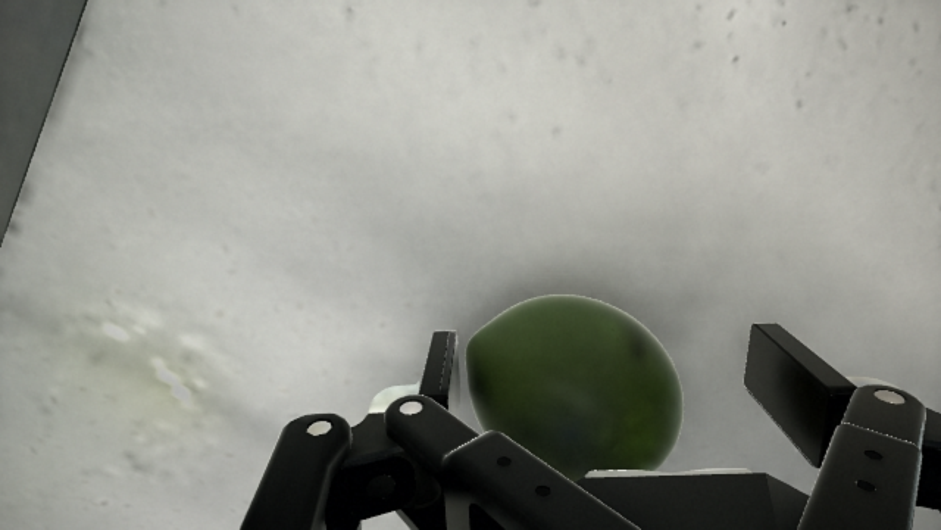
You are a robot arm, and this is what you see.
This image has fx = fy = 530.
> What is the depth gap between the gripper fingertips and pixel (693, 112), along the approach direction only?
11 millimetres from the fingertips.
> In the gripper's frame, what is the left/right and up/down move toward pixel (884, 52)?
Aligning the claw with pixel (884, 52) in the gripper's own frame takes 77 millimetres right and 85 millimetres up.
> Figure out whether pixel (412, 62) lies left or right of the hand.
For pixel (412, 62), it's left.
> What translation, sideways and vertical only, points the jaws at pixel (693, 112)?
The offset is 26 millimetres right and 69 millimetres up.
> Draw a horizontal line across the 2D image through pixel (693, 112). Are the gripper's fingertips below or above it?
The gripper's fingertips appear below pixel (693, 112) in the 2D image.
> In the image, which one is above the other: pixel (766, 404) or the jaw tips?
In the image, the jaw tips are above pixel (766, 404).
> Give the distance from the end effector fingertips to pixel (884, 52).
I estimate 115 millimetres.
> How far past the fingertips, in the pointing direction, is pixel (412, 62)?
About 7 millimetres, forward only.
